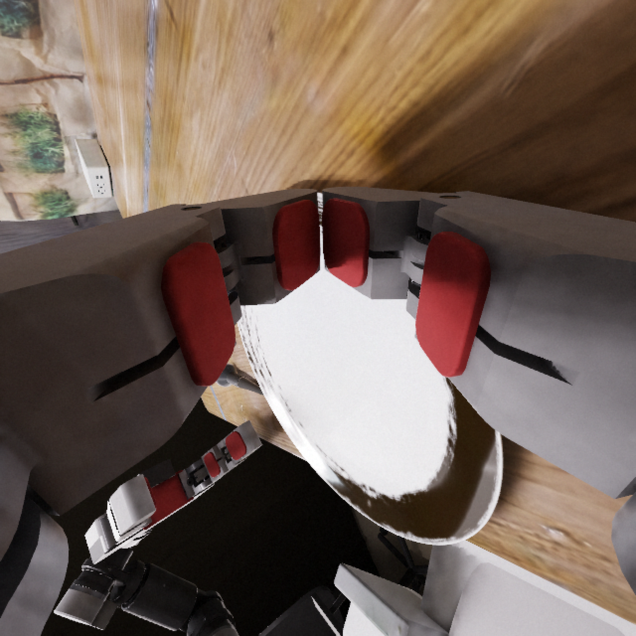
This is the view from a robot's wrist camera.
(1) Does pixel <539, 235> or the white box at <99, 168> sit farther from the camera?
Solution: white box at <99, 168>
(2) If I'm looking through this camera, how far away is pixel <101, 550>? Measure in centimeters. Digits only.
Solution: 33.8
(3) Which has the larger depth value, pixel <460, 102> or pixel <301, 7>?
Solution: pixel <301, 7>
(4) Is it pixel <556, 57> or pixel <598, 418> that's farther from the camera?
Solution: pixel <556, 57>
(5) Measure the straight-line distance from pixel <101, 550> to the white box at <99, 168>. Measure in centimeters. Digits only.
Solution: 75.7
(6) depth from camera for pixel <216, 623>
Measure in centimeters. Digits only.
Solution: 51.5
